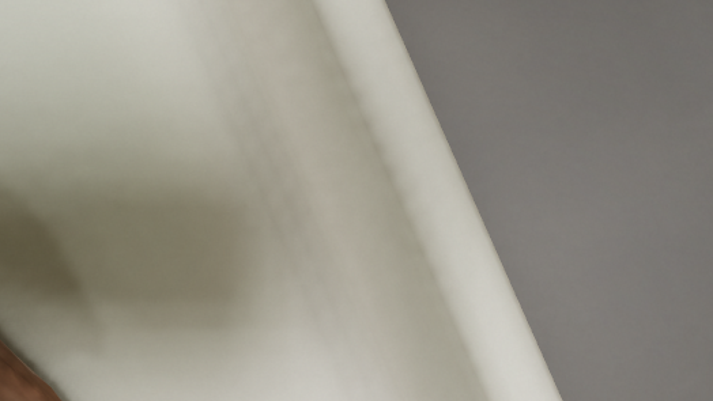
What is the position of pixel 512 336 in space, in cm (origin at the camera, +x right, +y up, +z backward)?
(2.2, -1.9, -20.3)

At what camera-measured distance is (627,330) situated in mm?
280

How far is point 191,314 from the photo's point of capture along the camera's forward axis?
0.891 feet

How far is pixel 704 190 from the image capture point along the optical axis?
0.285 metres

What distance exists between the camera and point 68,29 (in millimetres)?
278

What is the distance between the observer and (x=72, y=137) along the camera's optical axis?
27.5cm

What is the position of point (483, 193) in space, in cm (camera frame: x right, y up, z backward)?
(2.5, 0.1, -28.2)

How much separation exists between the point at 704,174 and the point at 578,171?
2.5cm

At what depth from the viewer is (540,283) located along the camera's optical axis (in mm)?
280

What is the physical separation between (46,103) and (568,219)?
0.102 meters

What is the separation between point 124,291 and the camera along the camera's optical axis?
271mm

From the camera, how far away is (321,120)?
0.232 meters

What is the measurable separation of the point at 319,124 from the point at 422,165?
0.112 ft

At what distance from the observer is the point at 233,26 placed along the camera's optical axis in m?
0.268

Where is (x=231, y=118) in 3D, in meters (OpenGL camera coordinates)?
(-0.024, 0.015, -0.276)
